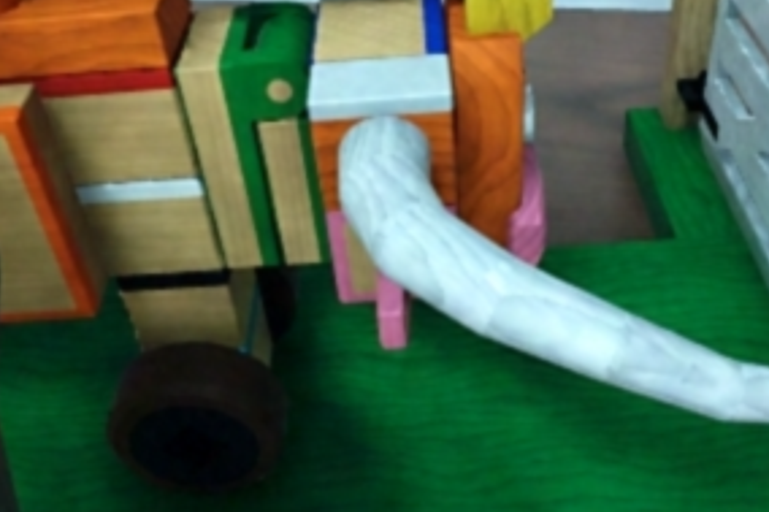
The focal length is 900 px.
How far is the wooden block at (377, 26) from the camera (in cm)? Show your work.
Real span ≈ 3.1 cm
Edges: (314, 30), (443, 22)
Span in the image = √((443 − 314)² + (30 − 22)²) = 129 px
Distance from the camera = focal length × real span ÷ span in the image = 900 × 3.1 ÷ 129 = 21.6 cm
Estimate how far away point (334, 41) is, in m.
0.212
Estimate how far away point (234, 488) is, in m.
0.275
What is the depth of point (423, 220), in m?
0.160
